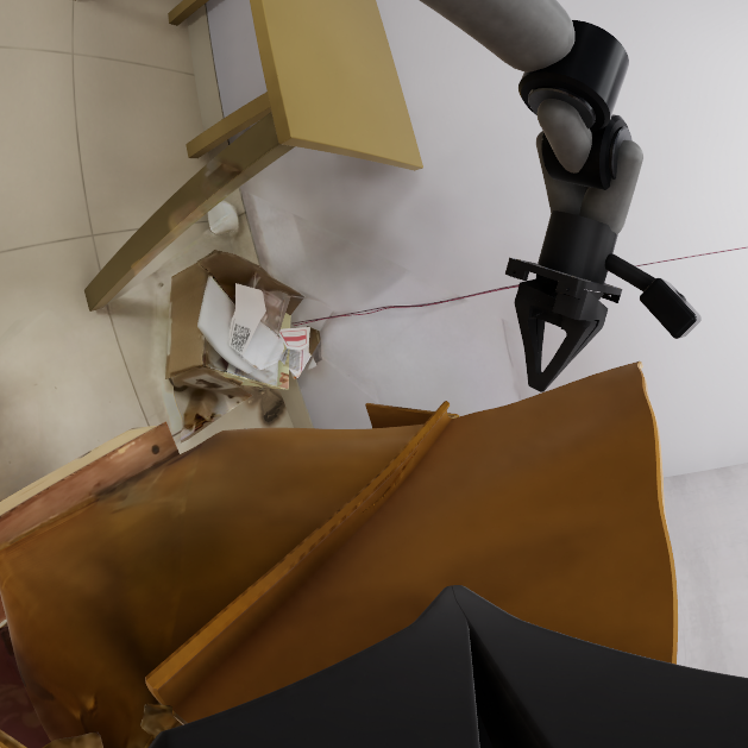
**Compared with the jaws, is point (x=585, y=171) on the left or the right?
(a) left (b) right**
(b)

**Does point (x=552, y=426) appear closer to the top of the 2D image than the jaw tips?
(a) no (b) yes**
(b)

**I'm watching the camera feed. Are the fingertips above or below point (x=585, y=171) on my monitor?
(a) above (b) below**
(b)

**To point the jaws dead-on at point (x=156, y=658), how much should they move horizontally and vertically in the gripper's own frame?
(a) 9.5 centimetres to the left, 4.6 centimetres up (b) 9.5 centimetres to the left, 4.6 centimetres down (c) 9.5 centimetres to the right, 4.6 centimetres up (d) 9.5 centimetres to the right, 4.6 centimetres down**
(b)

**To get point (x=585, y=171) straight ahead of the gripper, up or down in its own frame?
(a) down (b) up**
(b)

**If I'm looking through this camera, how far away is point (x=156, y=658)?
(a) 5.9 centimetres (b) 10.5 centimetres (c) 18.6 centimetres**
(b)

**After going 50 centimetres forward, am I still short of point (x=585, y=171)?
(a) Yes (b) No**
(b)

